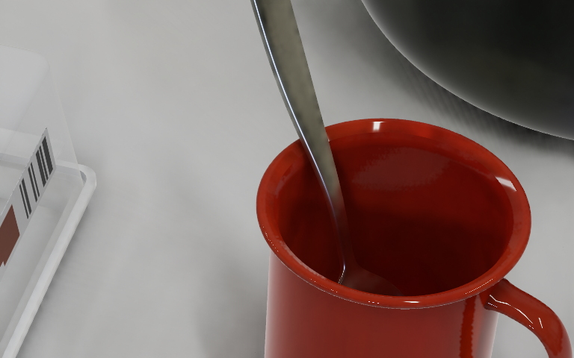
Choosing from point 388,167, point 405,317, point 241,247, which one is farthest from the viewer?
point 241,247

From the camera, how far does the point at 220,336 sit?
756 millimetres

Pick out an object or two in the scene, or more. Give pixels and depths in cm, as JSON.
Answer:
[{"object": "utensil", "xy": [308, 115], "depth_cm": 70.9}]

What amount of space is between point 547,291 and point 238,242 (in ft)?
0.388

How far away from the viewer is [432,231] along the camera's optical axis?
0.746m

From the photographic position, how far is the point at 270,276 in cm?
70.6

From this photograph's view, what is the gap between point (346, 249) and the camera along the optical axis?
72.0 cm

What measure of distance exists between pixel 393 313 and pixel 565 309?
0.128m

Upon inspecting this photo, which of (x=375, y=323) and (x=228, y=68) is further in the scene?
(x=228, y=68)

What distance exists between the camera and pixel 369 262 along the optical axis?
76.3cm

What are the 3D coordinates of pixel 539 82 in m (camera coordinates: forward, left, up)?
(0.808, -0.098, 0.038)

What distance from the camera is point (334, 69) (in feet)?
2.865

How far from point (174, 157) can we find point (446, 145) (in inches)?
5.75

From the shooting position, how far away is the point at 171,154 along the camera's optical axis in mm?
828

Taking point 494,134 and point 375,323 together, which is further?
point 494,134

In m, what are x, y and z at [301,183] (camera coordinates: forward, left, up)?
(0.718, -0.005, -0.002)

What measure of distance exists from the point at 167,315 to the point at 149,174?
0.078 meters

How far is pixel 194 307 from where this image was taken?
0.766 m
